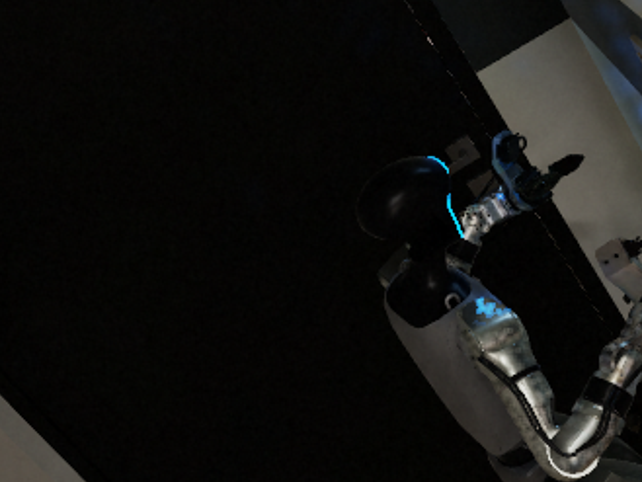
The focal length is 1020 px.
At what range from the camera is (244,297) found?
2263mm

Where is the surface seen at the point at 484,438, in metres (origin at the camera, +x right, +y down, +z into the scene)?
(0.245, 0.295, 1.508)

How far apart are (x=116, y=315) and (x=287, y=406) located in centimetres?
44.0

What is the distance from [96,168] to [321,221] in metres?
0.47

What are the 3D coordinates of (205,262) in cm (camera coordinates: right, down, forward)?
(-24.4, 4.6, 222.8)

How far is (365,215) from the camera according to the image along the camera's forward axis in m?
1.38

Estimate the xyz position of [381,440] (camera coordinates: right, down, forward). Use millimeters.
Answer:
(144, 473, 2421)

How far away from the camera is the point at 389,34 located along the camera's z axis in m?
2.01

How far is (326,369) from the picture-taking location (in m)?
2.34

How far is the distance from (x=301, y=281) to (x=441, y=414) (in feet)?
1.57

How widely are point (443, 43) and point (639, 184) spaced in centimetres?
53.0

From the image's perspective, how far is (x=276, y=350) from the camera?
91.28 inches

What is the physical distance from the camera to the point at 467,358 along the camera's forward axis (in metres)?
1.38

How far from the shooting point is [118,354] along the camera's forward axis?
2.33 m

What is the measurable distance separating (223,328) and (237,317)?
43mm

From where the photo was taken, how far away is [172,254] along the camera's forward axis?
2.22 m

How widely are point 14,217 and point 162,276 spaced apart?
321 mm

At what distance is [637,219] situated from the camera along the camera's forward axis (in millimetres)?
2165
